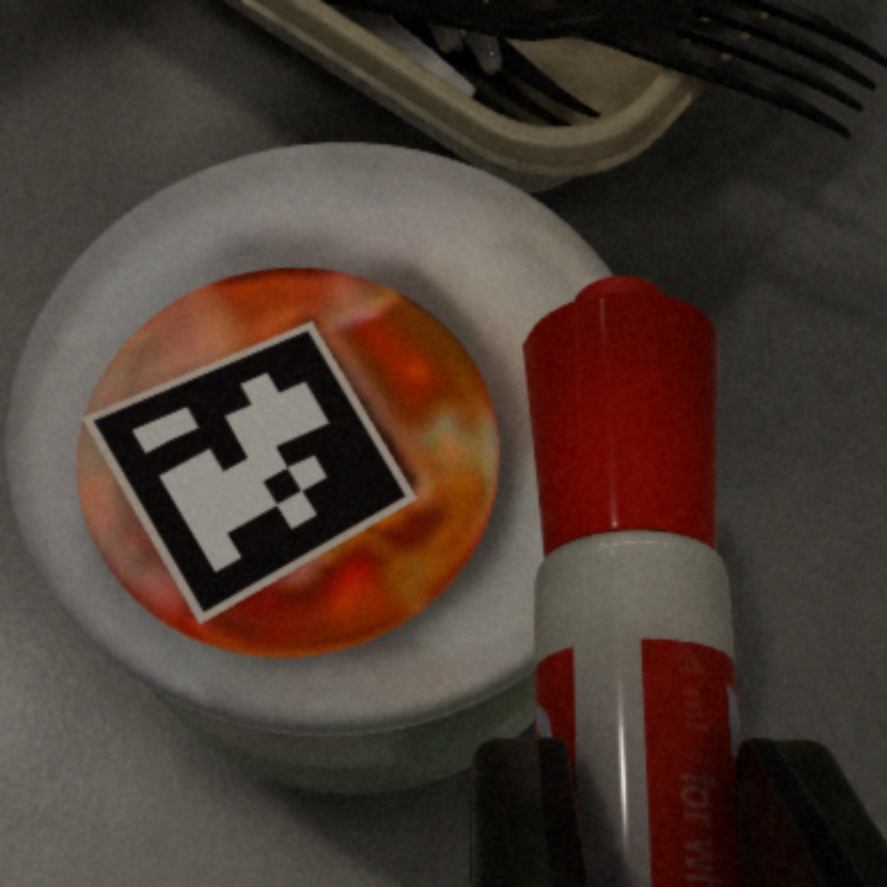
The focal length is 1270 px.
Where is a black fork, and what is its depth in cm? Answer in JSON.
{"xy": [658, 19], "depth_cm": 25.0}
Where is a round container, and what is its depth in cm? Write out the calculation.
Position in the image: (234, 512)
Edges: (75, 462), (499, 462)
Size in pixels = 499 − 75 = 424 px
True size ≈ 6.3 cm
Distance = focal length × true size / size in pixels = 1270 × 6.3 / 424 = 18.9 cm
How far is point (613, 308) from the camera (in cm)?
11.5
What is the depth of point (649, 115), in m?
0.246
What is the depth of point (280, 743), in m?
0.207
